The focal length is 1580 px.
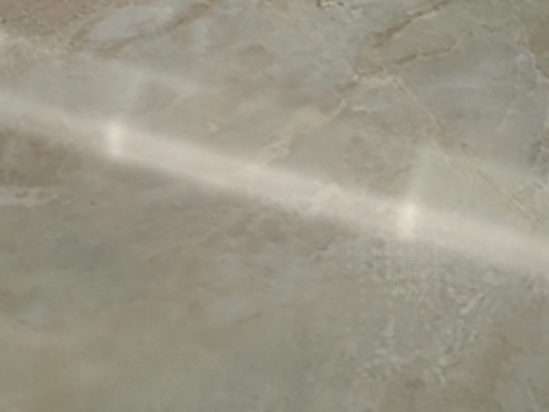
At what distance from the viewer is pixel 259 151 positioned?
51.6cm

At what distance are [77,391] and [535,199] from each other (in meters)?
0.157

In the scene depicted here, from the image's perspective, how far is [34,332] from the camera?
48.8cm

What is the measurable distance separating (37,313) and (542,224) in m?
0.161

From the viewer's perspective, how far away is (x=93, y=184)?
0.511 metres

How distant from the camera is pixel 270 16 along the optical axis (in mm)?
538

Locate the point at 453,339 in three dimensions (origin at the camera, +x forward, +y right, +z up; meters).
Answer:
(0.486, 0.054, -0.041)

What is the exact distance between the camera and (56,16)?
21.24 inches

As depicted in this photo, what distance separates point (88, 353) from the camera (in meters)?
0.485

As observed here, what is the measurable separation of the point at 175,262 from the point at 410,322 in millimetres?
75

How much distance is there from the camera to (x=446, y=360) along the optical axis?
19.03 inches

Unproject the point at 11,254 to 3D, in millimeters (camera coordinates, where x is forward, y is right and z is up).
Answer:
(500, -84, -15)

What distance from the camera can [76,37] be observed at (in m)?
0.536

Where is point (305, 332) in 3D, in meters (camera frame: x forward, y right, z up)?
(0.488, 0.009, -0.039)

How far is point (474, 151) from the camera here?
0.515 meters
